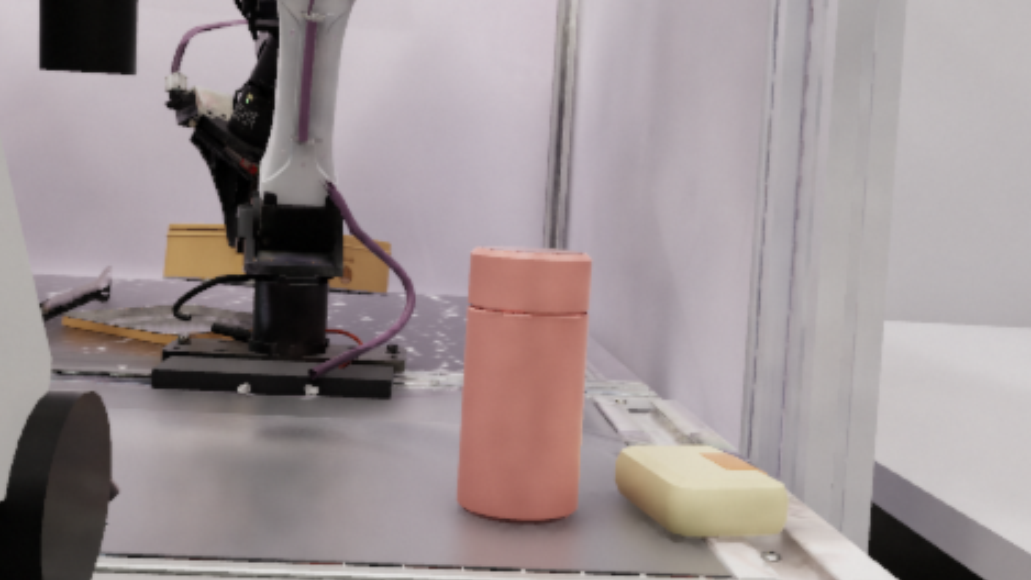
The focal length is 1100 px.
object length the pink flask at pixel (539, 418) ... 10.1 cm
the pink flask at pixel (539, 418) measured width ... 6.0 cm
